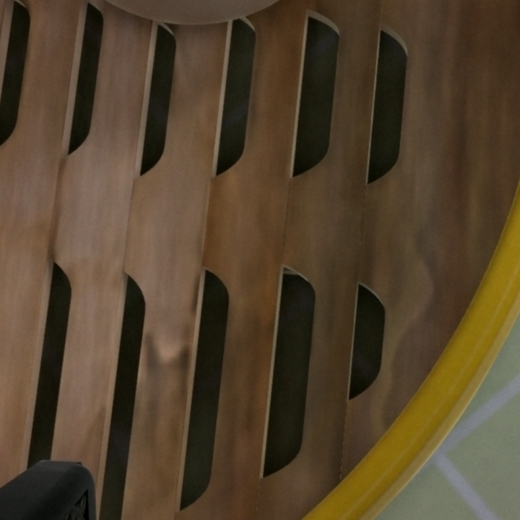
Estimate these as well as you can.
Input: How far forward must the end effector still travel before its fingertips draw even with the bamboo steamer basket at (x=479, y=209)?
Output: 9.0 centimetres
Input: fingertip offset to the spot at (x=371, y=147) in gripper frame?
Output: 1.2 centimetres left; 1.2 centimetres up; 12.2 centimetres forward
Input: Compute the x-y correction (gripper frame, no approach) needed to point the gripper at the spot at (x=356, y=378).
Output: 1.4 centimetres left; 3.0 centimetres down
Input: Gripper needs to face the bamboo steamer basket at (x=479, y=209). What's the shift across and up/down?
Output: 0.9 centimetres right; 0.9 centimetres up
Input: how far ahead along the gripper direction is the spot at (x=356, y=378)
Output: 9.9 centimetres
